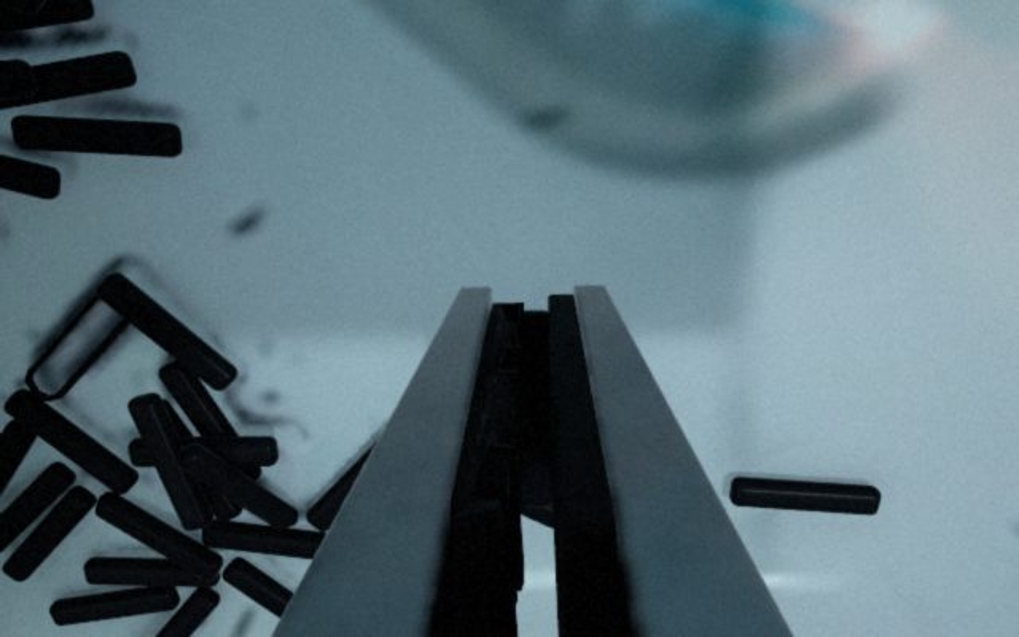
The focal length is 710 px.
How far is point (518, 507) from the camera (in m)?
0.063
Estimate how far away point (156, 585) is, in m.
0.136
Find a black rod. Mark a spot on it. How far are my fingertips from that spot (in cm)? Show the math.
Where the fingertips would meet: at (533, 366), depth ≈ 8.8 cm
Black rod: at (69, 432), depth ≈ 12.7 cm
Ahead = object depth - fingertip depth = 12.7 - 8.8 = 3.9 cm
Right of the fingertips ≈ -8.2 cm
Down from the fingertips ≈ 1.4 cm
Distance = √(ahead² + right² + down²) = √(3.9² + (-8.2)² + 1.4²) = 9.2 cm
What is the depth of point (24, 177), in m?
0.112
